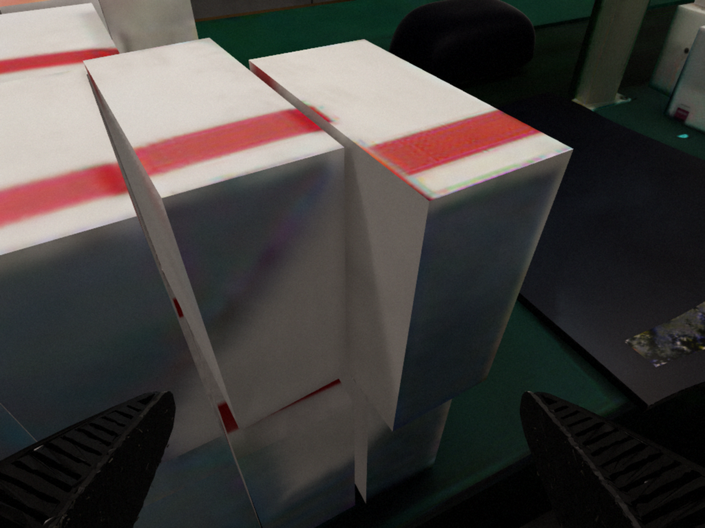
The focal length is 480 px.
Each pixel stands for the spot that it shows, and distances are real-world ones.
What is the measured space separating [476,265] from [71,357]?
142 millimetres

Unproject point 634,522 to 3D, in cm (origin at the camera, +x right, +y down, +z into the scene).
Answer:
(4.8, 4.4, 8.2)

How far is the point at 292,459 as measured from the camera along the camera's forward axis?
24.7 cm

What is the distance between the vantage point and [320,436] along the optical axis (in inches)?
9.70

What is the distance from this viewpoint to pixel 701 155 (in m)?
0.67

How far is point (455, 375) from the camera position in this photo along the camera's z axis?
0.23 m

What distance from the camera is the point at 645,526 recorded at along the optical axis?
8.2cm

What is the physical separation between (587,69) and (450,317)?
74.8 centimetres

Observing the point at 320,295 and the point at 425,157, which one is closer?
the point at 425,157

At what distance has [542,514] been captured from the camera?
2.592 feet

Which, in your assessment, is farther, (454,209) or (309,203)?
(309,203)

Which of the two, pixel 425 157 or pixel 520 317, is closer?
pixel 425 157

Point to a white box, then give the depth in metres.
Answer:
(216,181), 0.146 metres

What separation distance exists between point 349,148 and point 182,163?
55 mm

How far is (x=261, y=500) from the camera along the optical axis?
26.0 centimetres

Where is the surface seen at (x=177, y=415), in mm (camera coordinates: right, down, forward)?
(-75, 65, 204)

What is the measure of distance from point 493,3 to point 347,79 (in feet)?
2.69

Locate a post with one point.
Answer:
(618, 35)

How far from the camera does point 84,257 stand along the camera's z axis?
0.14 m
